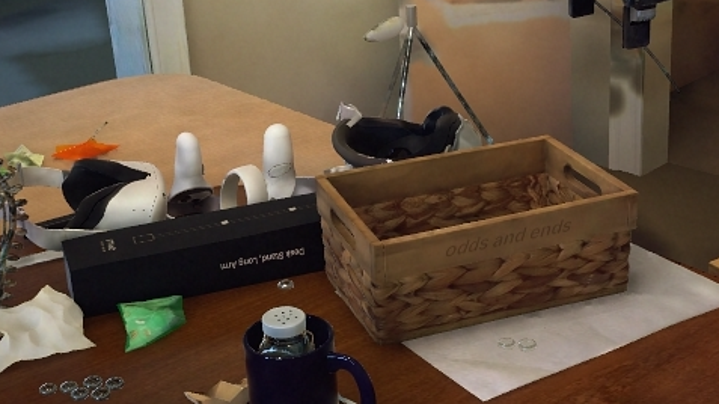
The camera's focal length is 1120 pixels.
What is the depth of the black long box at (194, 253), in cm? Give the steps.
Actual size ~ 10.2 cm
Edge pixels: (187, 215), (203, 295)
Apparent size = sqrt((203 - 187)**2 + (295 - 215)**2) = 82 px
Depth = focal length * actual size / apparent size = 1120 * 10.2 / 82 = 139.3 cm
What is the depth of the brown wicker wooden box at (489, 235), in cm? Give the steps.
Actual size ~ 34.5 cm
Edge pixels: (325, 265), (637, 209)
Apparent size = sqrt((637 - 325)**2 + (265 - 209)**2) = 317 px
Depth = focal length * actual size / apparent size = 1120 * 34.5 / 317 = 121.9 cm
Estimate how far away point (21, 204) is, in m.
1.221
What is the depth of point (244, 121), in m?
1.877
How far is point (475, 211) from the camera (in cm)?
134.5
